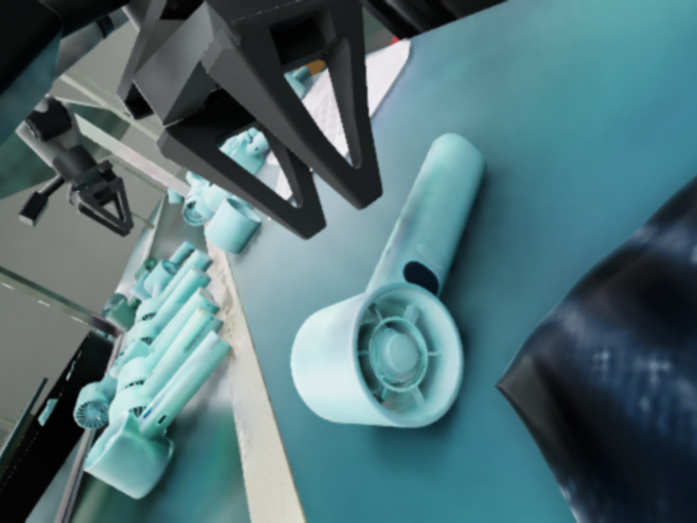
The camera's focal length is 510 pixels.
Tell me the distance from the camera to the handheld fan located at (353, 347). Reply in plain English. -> Approximately 17.9 cm.
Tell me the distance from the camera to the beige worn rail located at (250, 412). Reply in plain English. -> Approximately 35.0 cm.
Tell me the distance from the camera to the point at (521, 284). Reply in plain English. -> Approximately 20.7 cm.
